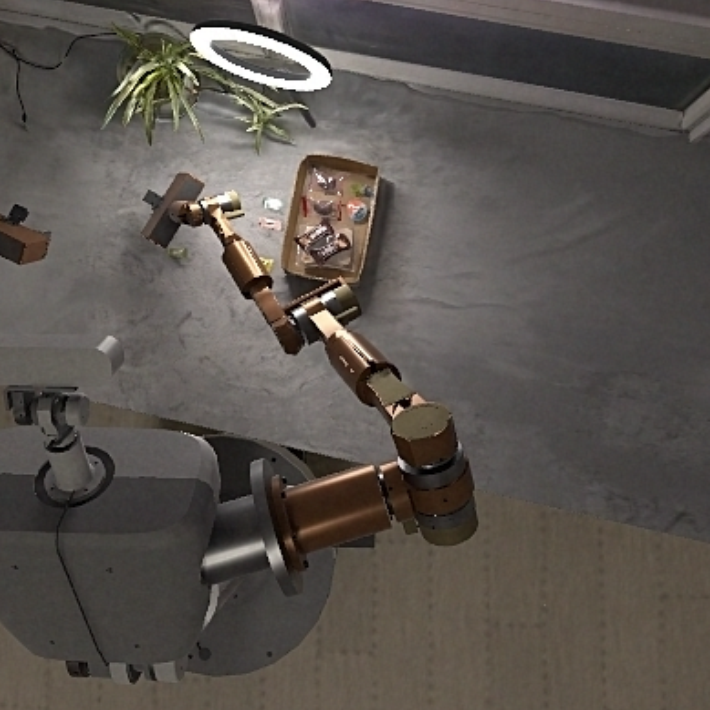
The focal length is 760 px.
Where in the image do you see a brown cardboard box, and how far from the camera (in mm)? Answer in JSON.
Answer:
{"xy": [360, 170], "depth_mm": 1655}

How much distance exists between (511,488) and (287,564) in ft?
2.815

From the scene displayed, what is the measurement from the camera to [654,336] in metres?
1.646

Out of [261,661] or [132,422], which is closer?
[261,661]

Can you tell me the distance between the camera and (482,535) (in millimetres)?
2099

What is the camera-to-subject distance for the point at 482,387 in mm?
1643

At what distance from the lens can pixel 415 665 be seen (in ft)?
6.826

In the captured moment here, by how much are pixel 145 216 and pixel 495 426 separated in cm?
89.9

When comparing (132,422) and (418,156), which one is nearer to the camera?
(418,156)

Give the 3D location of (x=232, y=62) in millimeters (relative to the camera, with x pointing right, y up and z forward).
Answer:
(-231, 552, 1396)

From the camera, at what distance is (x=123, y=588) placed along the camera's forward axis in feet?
2.793

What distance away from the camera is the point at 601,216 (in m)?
1.662

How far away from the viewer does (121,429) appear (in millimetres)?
914

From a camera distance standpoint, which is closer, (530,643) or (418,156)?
(418,156)

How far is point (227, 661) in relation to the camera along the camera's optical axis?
1742mm

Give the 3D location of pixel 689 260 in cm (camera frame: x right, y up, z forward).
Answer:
(70.7, 20.4, 165.5)

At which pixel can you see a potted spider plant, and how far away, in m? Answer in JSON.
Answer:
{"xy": [146, 66], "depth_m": 1.467}

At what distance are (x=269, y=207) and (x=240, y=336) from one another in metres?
0.296

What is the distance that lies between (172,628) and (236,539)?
143 mm

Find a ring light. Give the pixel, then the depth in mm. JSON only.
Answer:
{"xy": [309, 55], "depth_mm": 1241}
